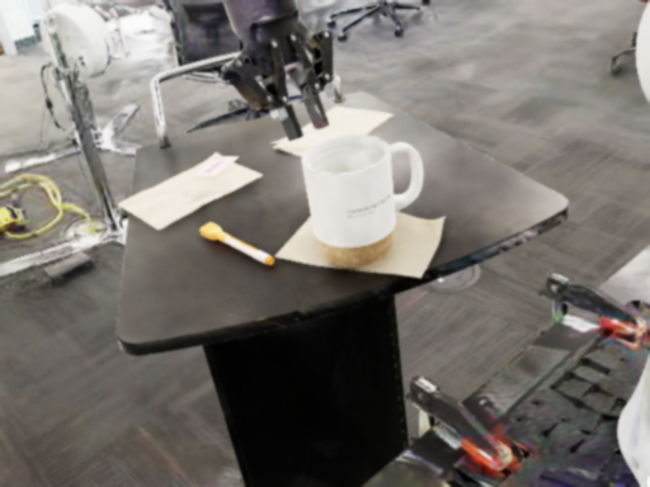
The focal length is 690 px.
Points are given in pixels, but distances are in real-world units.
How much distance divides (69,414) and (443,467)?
5.509 ft

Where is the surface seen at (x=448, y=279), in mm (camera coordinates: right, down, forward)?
(418, 122, 2317)

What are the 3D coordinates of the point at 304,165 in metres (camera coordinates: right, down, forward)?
(-0.020, -0.076, 0.668)

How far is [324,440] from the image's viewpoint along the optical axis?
1354 mm

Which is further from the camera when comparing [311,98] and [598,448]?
[311,98]

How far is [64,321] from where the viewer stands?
2.392 m

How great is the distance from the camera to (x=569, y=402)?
2.020 feet

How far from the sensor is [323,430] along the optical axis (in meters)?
1.339

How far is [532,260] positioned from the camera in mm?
2357

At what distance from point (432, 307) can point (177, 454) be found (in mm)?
905

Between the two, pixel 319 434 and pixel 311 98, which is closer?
pixel 311 98

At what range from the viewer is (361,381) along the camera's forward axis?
1.316 metres

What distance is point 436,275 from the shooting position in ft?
2.297

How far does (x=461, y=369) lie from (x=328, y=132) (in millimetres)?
1150

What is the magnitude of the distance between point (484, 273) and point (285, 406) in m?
1.233

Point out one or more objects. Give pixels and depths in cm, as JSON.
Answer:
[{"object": "pink sweetener sachet", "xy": [213, 165], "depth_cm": 95.6}, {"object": "white mug", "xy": [351, 201], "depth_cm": 65.7}, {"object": "orange marker", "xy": [258, 254], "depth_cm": 74.1}, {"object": "beige paper", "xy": [419, 245], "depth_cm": 72.8}]

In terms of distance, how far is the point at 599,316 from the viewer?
0.688 metres

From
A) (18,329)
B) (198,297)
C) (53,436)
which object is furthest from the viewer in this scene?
(18,329)
